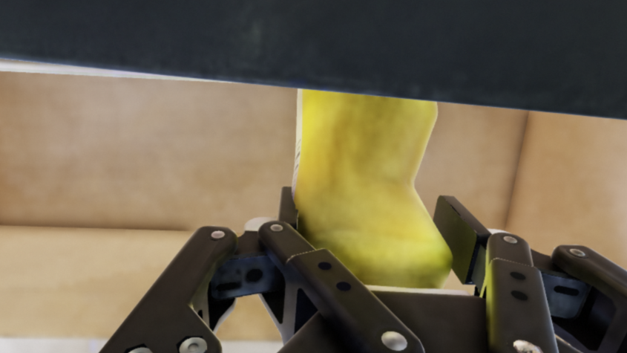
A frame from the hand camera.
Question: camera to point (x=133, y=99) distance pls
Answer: 220mm

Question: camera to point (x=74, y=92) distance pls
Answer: 215mm

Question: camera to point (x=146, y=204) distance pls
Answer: 236mm

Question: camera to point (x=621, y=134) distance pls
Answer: 179mm

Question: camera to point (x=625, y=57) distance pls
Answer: 73mm

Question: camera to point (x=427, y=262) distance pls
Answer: 123mm

